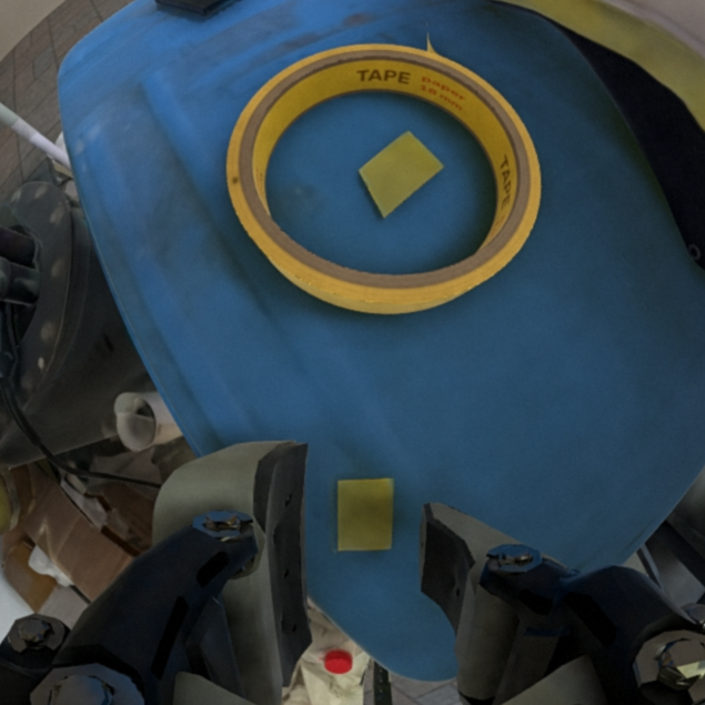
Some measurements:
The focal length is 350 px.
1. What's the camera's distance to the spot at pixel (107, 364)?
The depth is 32.5 centimetres.
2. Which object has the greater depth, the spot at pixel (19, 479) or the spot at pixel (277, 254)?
The farther one is the spot at pixel (19, 479).
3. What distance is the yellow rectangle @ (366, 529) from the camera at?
It's 9.7 centimetres away.
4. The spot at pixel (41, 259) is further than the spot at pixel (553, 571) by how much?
The spot at pixel (41, 259) sits 20.9 centimetres further back.
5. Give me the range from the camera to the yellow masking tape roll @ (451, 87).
8.8 centimetres or so.
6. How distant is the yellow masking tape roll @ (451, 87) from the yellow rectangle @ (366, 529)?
Estimated: 14.2 centimetres.
